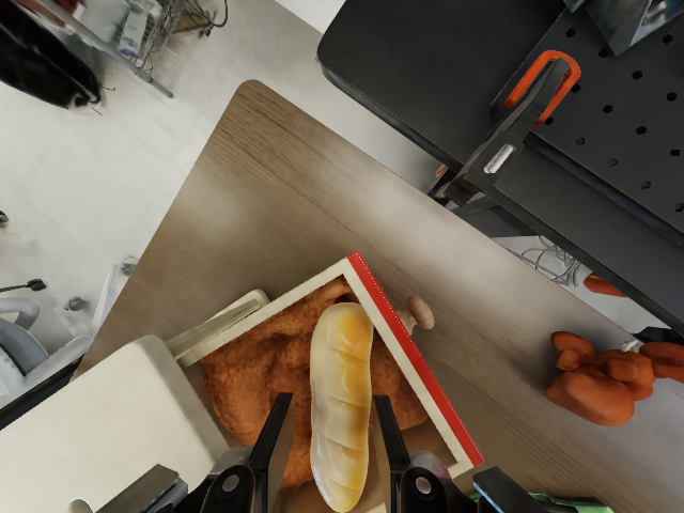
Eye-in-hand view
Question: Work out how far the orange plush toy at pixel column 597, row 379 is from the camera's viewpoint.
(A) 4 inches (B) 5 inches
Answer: B

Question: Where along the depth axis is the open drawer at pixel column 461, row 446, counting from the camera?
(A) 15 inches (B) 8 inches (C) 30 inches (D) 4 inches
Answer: D

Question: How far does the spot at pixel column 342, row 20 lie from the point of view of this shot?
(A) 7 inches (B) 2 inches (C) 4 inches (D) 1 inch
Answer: A

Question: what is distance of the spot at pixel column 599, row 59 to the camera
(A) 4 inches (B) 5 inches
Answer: B

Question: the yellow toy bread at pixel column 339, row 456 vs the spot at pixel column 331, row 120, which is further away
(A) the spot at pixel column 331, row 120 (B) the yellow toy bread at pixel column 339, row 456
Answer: A

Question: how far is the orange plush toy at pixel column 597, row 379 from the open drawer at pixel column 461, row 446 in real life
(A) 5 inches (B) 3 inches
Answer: A

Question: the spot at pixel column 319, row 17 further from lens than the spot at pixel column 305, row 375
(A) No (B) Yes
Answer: B

